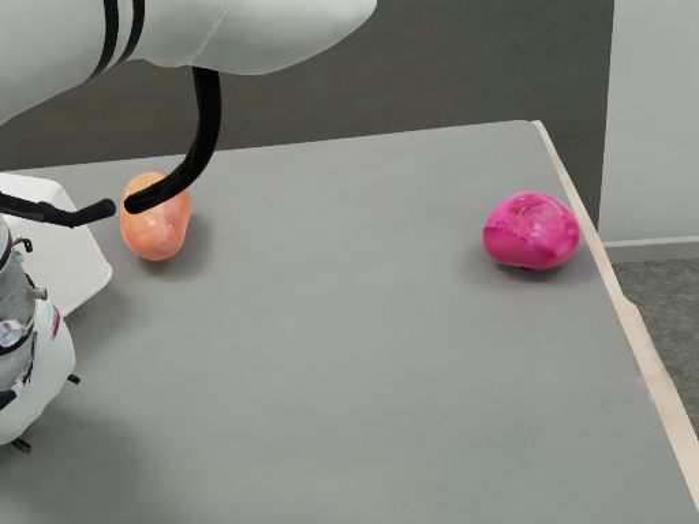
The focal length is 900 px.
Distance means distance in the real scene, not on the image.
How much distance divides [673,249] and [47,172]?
1.49 m

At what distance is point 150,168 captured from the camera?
1.03m

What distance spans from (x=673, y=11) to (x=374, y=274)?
120.6 centimetres

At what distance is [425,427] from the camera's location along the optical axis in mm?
661

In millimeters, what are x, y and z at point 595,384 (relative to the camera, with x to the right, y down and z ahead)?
(187, 93, 680)

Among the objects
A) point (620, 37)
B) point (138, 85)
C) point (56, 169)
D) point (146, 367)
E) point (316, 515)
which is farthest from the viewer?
point (620, 37)

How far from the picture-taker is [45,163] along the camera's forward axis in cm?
126.9

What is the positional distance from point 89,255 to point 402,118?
1.896 ft

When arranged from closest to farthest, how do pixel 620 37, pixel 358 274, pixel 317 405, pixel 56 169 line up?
pixel 317 405 < pixel 358 274 < pixel 56 169 < pixel 620 37

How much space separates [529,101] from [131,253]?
1.980 feet

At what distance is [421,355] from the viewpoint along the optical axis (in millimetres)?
726

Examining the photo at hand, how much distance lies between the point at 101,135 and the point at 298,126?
27.3 cm

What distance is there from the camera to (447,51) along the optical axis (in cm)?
117.5

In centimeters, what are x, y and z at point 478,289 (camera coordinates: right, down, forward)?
(11.3, 2.5, 78.7)

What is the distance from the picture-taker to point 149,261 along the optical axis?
873 mm

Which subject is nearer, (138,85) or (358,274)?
(358,274)

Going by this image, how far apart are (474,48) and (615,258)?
1038 millimetres

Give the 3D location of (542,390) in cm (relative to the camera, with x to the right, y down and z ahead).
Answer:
(14.7, 9.8, 68.0)

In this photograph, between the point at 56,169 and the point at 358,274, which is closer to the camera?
the point at 358,274

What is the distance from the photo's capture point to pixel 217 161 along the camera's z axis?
3.357 feet

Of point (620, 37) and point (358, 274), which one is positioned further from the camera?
point (620, 37)

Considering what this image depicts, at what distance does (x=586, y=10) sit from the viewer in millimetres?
1144

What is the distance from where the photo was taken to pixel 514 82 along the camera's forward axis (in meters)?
1.20
